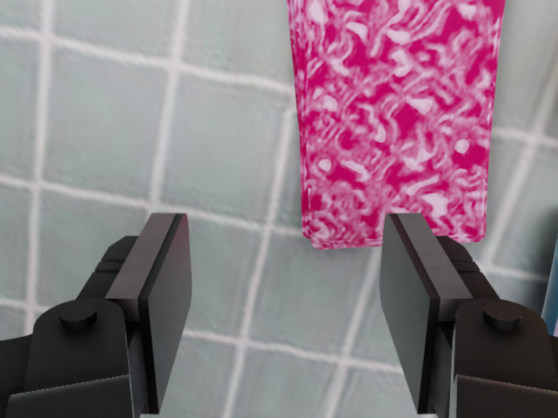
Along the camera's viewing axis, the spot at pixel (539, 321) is 8.3 centimeters out.
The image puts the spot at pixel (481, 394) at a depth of 6.2 centimeters.
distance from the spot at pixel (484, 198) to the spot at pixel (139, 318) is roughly 13.4 centimeters
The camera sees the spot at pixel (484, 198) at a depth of 19.1 centimeters.
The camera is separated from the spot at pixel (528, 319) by 8.4 centimeters.
